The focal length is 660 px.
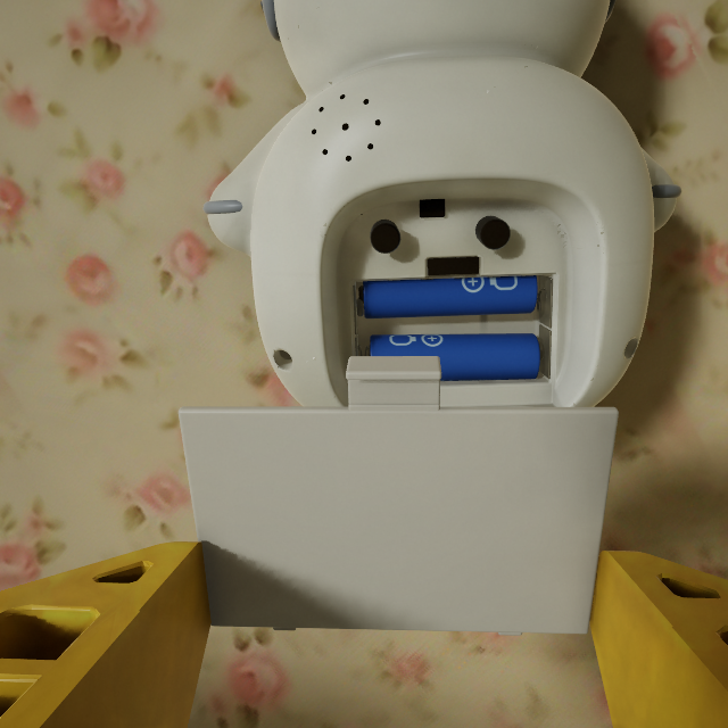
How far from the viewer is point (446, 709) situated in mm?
272

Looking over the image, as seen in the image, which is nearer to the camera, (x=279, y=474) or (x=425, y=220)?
(x=279, y=474)

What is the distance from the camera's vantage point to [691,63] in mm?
236

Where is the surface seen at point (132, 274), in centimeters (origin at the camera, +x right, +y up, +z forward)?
(-8.8, 3.4, 24.9)

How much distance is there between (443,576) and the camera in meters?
0.09

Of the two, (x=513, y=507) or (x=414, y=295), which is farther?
(x=414, y=295)

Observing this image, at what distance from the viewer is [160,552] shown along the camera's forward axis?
0.09m

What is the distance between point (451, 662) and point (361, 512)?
0.21 meters

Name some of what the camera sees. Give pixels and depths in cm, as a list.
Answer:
- blue battery [395,306]: 18.4 cm
- white battery cover [466,504]: 8.8 cm

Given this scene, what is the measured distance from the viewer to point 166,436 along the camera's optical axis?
258 millimetres

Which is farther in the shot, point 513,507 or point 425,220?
point 425,220

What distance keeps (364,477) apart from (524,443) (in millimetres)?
21

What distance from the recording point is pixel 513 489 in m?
0.09

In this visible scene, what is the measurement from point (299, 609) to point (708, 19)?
9.76 inches

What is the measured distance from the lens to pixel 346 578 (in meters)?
0.09

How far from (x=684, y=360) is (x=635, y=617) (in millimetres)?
199

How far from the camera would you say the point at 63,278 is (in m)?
0.25

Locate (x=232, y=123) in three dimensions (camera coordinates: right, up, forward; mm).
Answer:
(-48, 88, 241)
